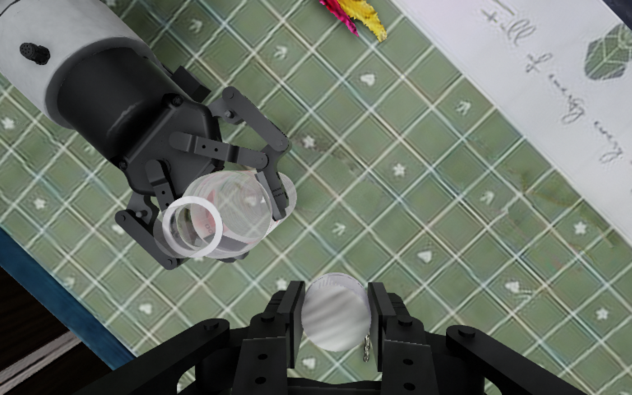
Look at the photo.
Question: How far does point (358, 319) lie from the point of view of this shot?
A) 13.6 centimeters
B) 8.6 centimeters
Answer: A) 13.6 centimeters

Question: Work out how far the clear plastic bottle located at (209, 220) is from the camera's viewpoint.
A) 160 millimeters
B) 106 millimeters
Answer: A) 160 millimeters

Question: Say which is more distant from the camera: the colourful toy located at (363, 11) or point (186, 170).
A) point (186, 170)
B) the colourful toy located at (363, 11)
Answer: B) the colourful toy located at (363, 11)

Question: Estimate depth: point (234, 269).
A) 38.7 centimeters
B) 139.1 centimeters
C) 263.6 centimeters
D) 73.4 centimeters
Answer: A) 38.7 centimeters

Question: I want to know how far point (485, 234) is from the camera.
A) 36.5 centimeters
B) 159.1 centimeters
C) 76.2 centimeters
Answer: A) 36.5 centimeters

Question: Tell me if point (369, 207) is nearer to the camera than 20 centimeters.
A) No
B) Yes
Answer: A) No

